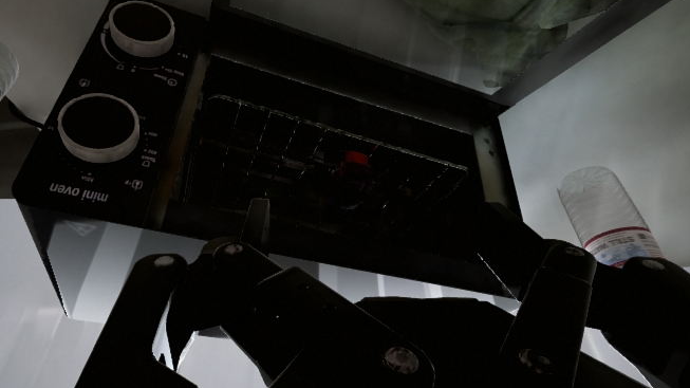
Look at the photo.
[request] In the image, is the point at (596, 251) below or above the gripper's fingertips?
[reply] In the image, the point at (596, 251) is below the gripper's fingertips.
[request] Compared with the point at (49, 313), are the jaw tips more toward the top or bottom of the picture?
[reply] The jaw tips are nearer the top of the picture than the point at (49, 313).
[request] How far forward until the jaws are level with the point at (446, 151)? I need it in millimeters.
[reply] 227 mm forward.
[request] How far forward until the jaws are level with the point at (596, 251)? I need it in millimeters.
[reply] 203 mm forward.
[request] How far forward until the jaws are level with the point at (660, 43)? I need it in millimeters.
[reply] 203 mm forward.
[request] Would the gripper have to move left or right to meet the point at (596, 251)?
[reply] Easy: right.
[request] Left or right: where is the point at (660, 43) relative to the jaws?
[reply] Right, judging by the image.
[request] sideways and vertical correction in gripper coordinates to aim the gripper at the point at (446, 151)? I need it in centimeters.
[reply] Move the gripper 12.3 cm right and 4.5 cm down.
